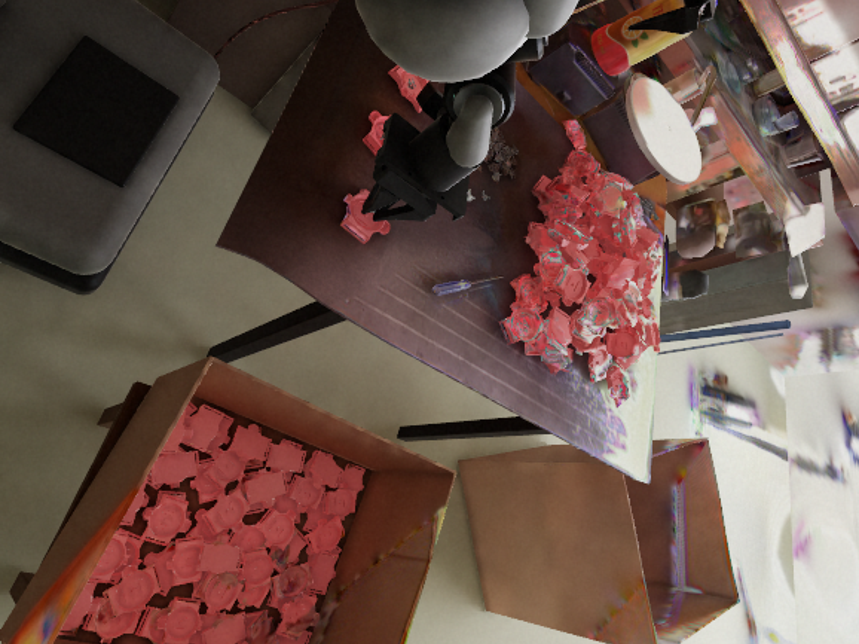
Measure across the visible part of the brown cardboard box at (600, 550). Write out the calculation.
Physical span ≈ 62.5 cm
Edges: (478, 571), (725, 530)
Apparent span = √((725 - 478)² + (571 - 530)²) = 250 px
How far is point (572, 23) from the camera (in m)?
0.858
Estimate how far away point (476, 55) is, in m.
0.200
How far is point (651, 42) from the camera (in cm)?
84.2
